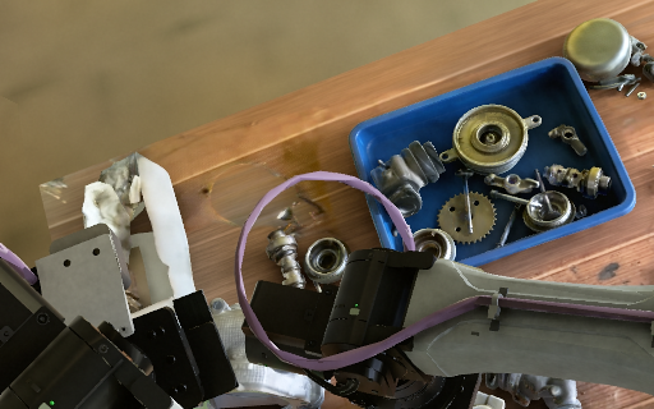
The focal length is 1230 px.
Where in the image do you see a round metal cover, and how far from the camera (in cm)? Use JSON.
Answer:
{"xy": [599, 53], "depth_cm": 123.2}

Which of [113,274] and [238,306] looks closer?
[113,274]

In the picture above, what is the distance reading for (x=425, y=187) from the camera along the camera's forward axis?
1.232m

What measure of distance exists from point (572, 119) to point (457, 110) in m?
0.116

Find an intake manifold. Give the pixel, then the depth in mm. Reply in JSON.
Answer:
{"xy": [427, 164], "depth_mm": 1200}

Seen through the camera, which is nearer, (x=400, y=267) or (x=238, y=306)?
(x=400, y=267)

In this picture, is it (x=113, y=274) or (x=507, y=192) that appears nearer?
(x=113, y=274)

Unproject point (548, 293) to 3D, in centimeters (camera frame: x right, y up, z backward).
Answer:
(12.9, -5.2, -71.7)

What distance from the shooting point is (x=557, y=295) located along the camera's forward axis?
714 millimetres

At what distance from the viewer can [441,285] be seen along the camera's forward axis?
0.749m

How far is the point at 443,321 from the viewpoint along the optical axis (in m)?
0.736

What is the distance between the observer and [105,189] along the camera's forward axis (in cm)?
124.8

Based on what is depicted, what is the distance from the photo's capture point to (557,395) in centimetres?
107.1

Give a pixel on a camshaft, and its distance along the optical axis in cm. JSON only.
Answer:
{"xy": [584, 182], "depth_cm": 117.9}

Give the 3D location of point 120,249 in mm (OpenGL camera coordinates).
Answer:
(-135, -30, -804)

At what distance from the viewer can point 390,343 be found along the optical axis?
28.99 inches

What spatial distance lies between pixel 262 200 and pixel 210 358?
110 mm

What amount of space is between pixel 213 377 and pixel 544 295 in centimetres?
22.1

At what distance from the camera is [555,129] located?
4.018 ft

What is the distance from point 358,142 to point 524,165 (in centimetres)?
16.8
